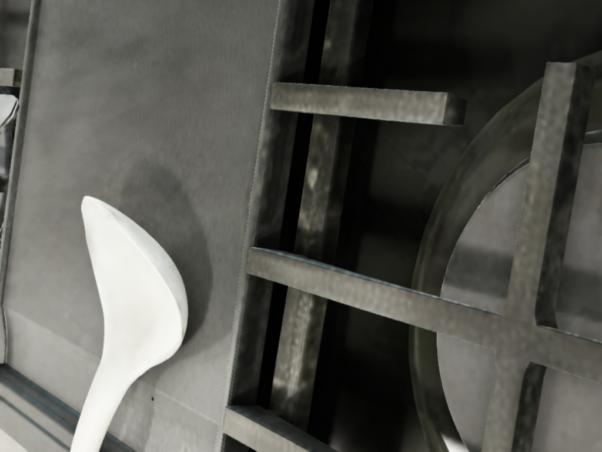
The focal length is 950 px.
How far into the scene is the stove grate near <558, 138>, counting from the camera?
10 in.
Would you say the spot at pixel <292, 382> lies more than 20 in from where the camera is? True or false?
False.
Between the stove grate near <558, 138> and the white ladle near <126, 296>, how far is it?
9 in.
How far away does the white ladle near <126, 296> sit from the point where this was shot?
16 in.
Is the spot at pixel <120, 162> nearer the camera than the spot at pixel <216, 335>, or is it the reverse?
The spot at pixel <216, 335>.
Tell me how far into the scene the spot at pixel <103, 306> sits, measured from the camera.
16 in.
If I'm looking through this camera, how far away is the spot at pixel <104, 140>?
18 in.
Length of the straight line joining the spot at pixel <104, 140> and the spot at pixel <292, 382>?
7 in.
